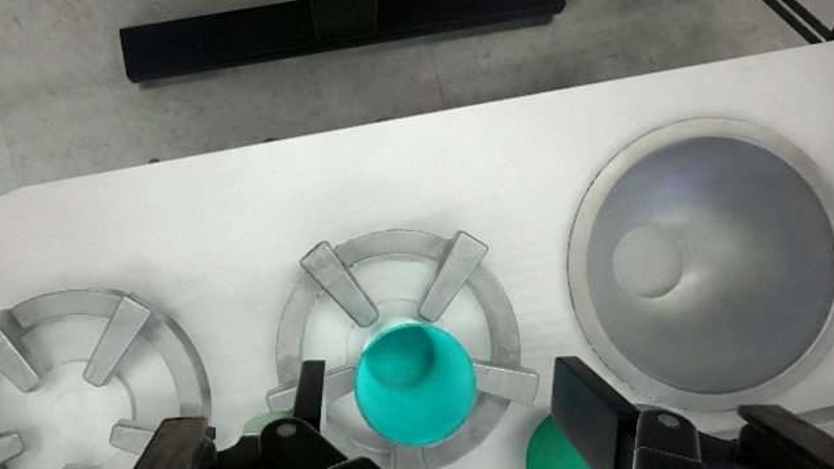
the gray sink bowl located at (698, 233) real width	16.4 centimeters.
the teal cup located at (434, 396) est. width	4.9 centimeters.
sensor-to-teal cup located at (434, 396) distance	24.1 centimeters.
